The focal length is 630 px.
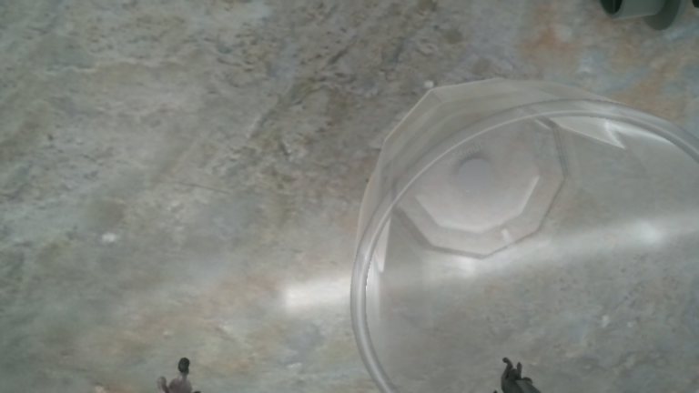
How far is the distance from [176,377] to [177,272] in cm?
4.5

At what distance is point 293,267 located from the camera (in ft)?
0.742

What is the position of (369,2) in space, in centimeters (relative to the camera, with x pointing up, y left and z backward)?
(6.0, -0.6, -19.6)

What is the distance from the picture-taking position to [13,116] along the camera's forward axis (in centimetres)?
20.8

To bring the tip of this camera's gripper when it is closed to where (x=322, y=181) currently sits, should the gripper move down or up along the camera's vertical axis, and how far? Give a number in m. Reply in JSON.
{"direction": "up", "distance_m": 0.039}

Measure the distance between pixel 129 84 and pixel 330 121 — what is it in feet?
0.216

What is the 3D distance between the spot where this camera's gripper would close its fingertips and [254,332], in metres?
0.145

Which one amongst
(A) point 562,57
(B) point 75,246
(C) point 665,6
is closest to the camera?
(C) point 665,6

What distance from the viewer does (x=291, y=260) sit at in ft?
0.739

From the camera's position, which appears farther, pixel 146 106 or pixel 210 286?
pixel 210 286

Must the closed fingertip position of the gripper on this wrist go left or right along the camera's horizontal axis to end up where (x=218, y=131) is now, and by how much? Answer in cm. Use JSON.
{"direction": "left", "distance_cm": 4.4}

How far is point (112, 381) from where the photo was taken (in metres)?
0.243

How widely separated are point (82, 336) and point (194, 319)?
0.141 ft

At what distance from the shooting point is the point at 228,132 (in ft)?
0.688

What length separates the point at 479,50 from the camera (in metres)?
0.201

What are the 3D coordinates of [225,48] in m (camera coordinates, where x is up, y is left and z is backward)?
(0.047, 0.039, -0.201)

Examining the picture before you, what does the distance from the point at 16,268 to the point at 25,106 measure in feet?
0.197

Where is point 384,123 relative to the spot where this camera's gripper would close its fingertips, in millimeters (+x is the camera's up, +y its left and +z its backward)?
(58, -11, -113)

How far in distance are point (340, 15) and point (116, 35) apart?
0.233 feet

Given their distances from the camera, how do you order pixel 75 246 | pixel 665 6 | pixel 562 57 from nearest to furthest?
pixel 665 6 → pixel 562 57 → pixel 75 246

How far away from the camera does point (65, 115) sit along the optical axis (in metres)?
0.208

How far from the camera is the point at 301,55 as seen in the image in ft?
0.660

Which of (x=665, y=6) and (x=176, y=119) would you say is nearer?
(x=665, y=6)

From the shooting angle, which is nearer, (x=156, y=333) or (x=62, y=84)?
(x=62, y=84)

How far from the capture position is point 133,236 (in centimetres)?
22.2

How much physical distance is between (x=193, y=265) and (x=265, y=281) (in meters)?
0.026

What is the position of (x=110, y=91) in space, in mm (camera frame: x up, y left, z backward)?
(34, 77, -205)
